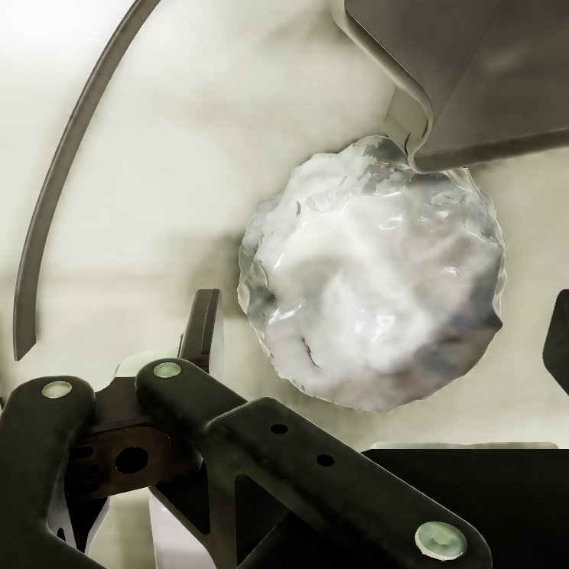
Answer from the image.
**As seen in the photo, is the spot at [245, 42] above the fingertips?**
Yep.

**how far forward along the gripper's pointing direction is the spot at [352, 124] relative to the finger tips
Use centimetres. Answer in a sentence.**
The forward offset of the spot at [352, 124] from the gripper's fingertips along the gripper's axis is 2.1 centimetres.

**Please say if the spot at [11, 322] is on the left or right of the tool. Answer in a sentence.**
Horizontally, the spot at [11, 322] is offset from the gripper to the left.

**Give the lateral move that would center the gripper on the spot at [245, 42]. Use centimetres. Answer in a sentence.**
The side-to-side move that centers the gripper on the spot at [245, 42] is 3.5 centimetres left.

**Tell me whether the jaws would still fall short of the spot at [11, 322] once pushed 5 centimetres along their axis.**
nope

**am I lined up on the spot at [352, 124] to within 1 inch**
nope

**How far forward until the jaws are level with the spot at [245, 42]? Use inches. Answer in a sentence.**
Moving straight along its axis, the tool tip reaches the level of the spot at [245, 42] after 0.8 inches.

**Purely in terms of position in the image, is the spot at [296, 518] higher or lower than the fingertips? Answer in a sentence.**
The spot at [296, 518] is lower in the image.

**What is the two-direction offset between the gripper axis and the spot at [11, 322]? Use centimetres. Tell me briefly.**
Move 11.1 centimetres left and 1.7 centimetres down.

